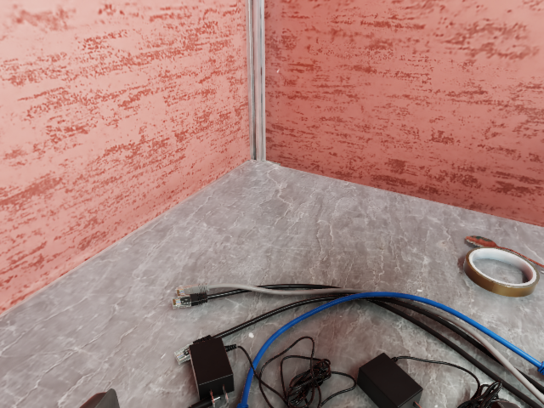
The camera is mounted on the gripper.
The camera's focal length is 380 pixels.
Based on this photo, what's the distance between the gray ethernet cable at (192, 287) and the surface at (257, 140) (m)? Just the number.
0.51
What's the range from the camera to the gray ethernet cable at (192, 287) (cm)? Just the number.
48
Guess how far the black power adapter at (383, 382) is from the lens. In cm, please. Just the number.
36
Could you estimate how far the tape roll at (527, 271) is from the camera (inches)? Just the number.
21
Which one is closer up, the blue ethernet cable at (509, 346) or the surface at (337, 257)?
blue ethernet cable at (509, 346)
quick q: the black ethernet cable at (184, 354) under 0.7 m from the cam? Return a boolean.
true
